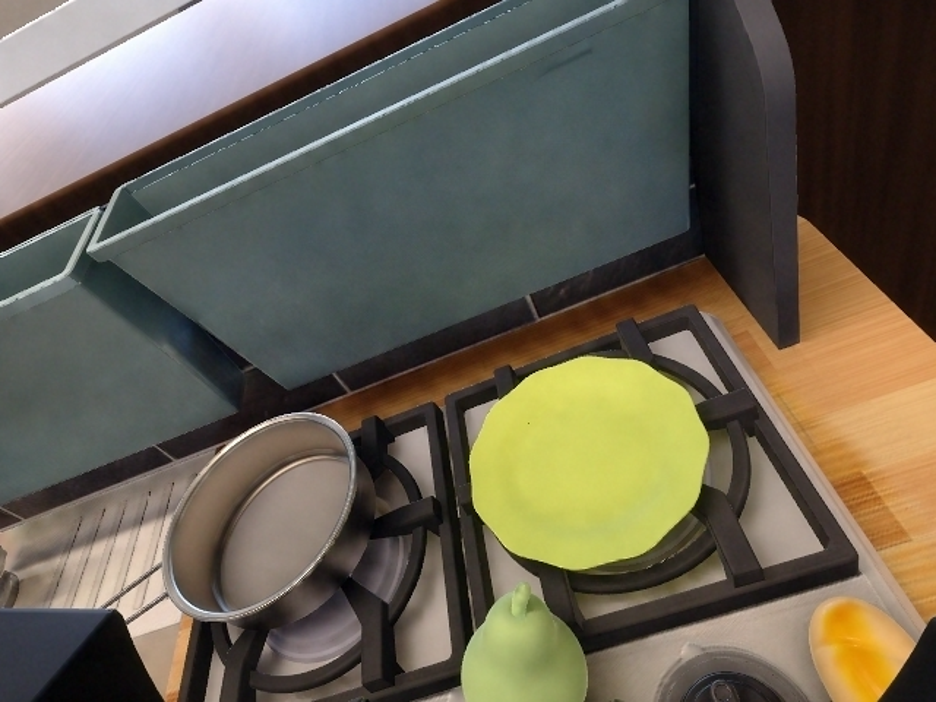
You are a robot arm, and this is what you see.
Q: Check the distance from my fingertips to the yellow green plate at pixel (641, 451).
A: around 4.9 inches
Q: How far is the spot at pixel (857, 461) from where the fingertips are?
A: around 7.2 inches
Q: In the eye-in-hand camera, how far vertically is the spot at pixel (708, 132) from the gripper's approach line?
A: up by 5.3 inches
Q: How far do the arm's fingertips sit from the spot at pixel (272, 337)?
A: around 8.1 inches
Q: Check: the spot at pixel (708, 132) lies to the left of the end effector?
A: nope
Q: i need the depth for the spot at pixel (708, 132)
A: around 10.3 inches
